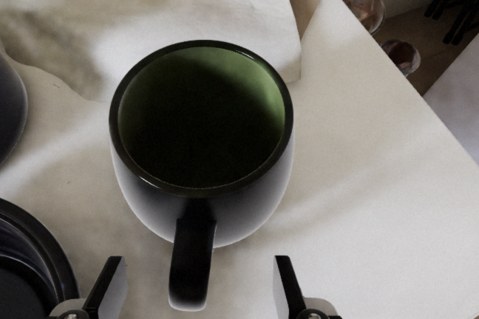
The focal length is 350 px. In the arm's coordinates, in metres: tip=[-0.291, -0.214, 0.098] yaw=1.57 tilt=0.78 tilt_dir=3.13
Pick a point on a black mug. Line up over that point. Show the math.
Black mug: at (228, 140)
Spot straight below the gripper: (203, 272)
Offset right in the picture: about 0.015 m
Offset up in the picture: about 0.097 m
Picture right, in the arm's axes = (cos(yaw), sin(yaw)) = (cos(1.57), sin(1.57)) = (0.001, 1.000)
Picture up, in the arm's axes = (-sin(yaw), cos(yaw)) = (-1.000, 0.001)
Move = offset right * picture right + offset up * picture up = 0.015 * (0.001, 1.000) + 0.097 * (-1.000, 0.001) = (-0.097, 0.015) m
Goal = tip + move = (-0.291, -0.214) + (-0.097, 0.015) = (-0.388, -0.199) m
Length of the move = sqrt((-0.097)^2 + 0.015^2) = 0.098 m
Lined up before moving (within 0.02 m)? 0.098 >= 0.02, so no
